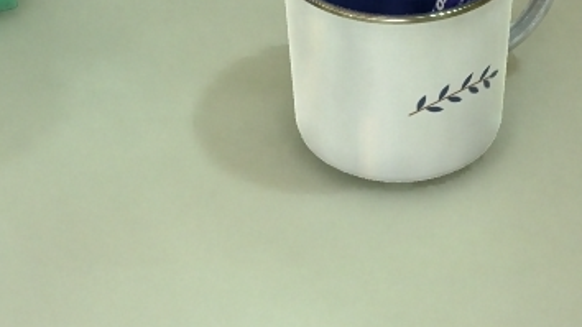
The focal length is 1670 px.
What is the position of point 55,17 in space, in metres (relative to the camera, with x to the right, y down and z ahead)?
(-0.110, -0.068, 0.783)

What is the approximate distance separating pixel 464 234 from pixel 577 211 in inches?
1.87

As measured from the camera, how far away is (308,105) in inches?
26.63

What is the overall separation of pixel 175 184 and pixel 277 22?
0.120 m

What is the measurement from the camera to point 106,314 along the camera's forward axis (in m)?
0.631

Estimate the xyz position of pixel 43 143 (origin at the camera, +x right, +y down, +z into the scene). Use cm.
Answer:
(-10.5, -0.8, 71.1)

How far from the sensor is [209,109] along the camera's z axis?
725 millimetres

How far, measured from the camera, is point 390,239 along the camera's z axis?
2.155ft

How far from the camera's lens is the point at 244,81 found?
0.739 metres

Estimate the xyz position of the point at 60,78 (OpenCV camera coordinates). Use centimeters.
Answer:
(-10.3, -3.8, 74.6)

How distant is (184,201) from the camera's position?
0.679 meters

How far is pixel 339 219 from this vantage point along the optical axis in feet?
2.188

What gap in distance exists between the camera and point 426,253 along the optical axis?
2.131ft

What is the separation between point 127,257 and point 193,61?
128 mm

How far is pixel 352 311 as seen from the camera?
0.627m
